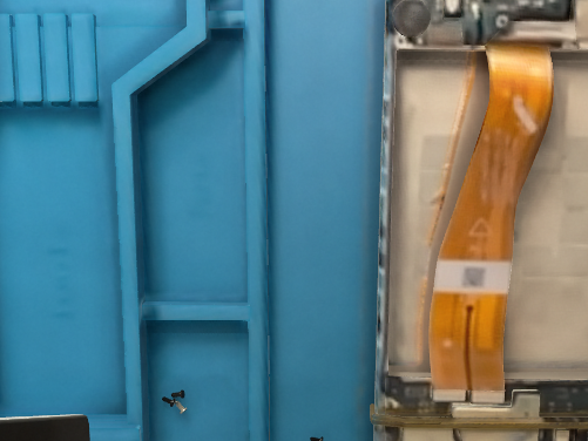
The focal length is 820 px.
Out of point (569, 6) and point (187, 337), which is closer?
point (569, 6)

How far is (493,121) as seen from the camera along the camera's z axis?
21.4 cm

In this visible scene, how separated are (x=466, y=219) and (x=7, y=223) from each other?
0.427 feet

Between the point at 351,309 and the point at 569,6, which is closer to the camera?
the point at 569,6

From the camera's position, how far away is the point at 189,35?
219mm

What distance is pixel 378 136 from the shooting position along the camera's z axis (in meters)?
0.229

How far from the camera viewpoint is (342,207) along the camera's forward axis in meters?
0.233

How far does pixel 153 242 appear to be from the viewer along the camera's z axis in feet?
0.778

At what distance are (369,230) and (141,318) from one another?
7.0 centimetres

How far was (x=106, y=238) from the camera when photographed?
237mm

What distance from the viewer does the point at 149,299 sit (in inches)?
9.44

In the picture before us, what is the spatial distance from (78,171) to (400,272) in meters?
0.096

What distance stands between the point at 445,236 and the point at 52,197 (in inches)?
4.39

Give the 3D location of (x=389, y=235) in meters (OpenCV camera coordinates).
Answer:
(0.026, 0.004, 0.225)

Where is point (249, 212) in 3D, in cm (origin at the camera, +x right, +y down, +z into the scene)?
(-1.3, -0.2, 23.1)

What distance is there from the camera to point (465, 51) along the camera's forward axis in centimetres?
22.1

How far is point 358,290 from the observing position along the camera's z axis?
23.6 cm

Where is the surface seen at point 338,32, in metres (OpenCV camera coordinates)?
(0.012, -0.052, 0.225)

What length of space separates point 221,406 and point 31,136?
95 mm

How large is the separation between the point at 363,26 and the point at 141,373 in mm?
116

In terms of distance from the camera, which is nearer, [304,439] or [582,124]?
[582,124]
